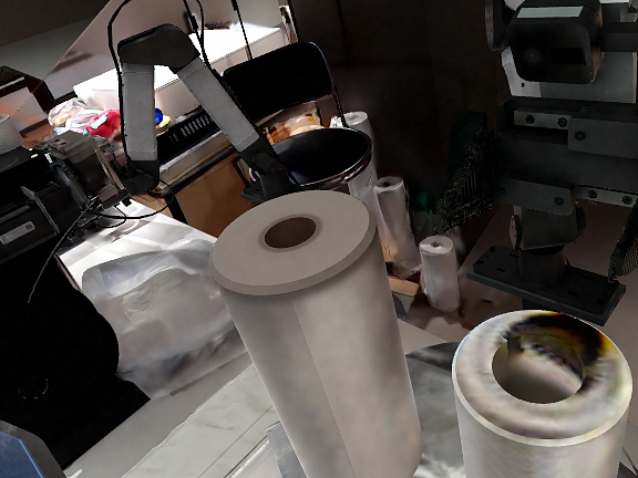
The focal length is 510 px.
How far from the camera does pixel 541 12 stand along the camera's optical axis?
243mm

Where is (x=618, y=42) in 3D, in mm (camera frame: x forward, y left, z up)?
(237, -146, 96)

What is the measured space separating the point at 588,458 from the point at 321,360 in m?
0.207

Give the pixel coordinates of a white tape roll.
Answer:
(6, 139)

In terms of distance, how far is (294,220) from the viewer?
1.179 feet

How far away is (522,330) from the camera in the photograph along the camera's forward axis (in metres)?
0.166

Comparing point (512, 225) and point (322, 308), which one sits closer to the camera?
point (322, 308)

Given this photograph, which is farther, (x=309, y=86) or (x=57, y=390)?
(x=309, y=86)

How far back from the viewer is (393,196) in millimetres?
1887

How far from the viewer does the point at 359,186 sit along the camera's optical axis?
6.319ft

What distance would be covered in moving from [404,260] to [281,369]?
1.758 metres

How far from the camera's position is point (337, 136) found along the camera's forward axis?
160.8 centimetres

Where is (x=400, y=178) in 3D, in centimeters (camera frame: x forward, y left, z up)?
(191.8, -31.1, 23.0)

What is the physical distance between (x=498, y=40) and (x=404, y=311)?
1.445 meters

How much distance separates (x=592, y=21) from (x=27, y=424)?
76.3 cm

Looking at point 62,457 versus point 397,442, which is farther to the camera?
point 62,457

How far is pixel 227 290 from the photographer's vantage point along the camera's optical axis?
1.039 feet

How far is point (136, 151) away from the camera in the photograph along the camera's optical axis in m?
0.981
